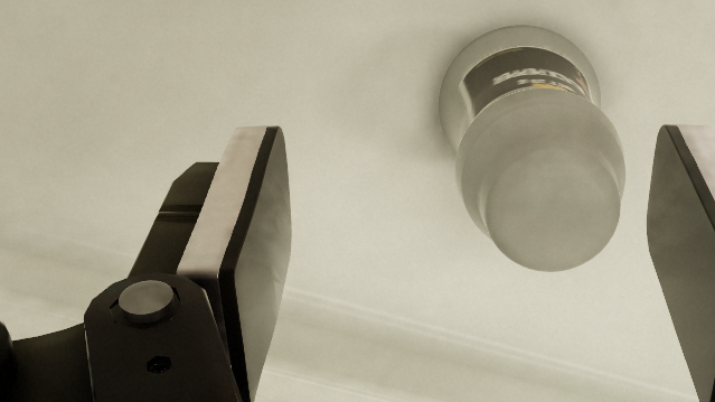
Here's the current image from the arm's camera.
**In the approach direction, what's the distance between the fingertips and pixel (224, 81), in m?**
Still 0.112 m.

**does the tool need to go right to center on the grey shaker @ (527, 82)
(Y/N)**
Y

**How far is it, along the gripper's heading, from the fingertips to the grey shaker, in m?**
0.081 m forward.

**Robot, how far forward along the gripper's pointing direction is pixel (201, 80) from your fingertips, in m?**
Roughly 0.112 m ahead of the tips.

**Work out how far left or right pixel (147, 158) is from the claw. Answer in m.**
It comes to 0.085 m left.

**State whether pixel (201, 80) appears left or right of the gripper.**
Looks like left.

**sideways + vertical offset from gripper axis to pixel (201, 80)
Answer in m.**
Shift 0.068 m left and 0.037 m down.

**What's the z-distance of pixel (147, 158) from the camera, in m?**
I'd say 0.270 m.

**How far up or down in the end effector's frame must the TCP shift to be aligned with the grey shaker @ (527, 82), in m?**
Move 0.023 m down.

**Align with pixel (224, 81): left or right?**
From what I can see, left.

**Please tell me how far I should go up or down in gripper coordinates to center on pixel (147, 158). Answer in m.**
Go 0.060 m down.

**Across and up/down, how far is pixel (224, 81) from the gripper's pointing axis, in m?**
Move 0.062 m left and 0.038 m down.

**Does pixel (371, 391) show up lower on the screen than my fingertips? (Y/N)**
Y.

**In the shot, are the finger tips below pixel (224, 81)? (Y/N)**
Y.

